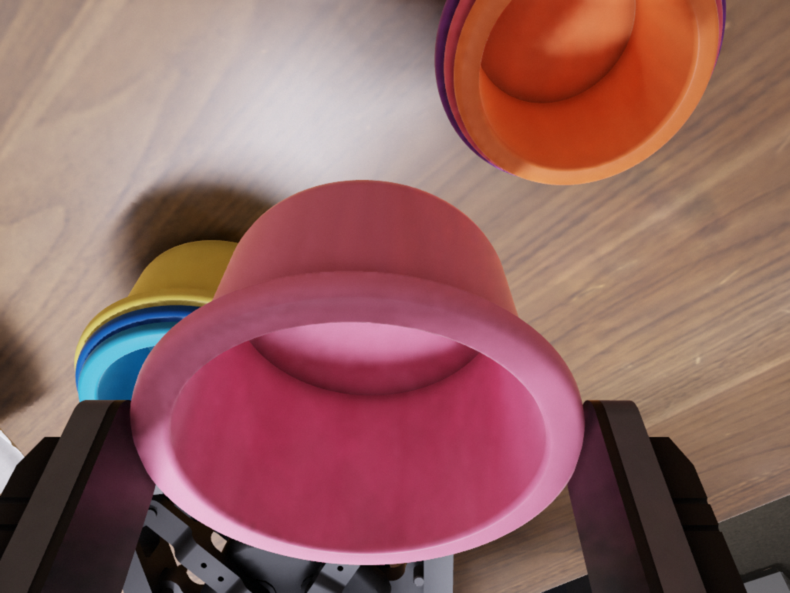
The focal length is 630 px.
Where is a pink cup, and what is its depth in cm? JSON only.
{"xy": [312, 340], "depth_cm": 13.8}
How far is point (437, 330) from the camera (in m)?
0.083
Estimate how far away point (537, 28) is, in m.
0.171
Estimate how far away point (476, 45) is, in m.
0.139
